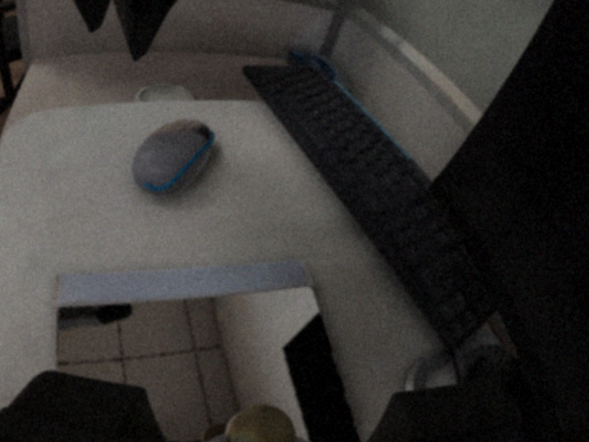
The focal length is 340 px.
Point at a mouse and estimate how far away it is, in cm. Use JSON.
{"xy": [153, 167], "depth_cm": 28.2}
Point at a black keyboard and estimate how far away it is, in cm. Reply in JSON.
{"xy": [353, 156], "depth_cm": 36.8}
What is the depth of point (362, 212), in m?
0.320
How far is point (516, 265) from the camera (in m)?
0.190
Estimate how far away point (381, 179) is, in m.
0.354
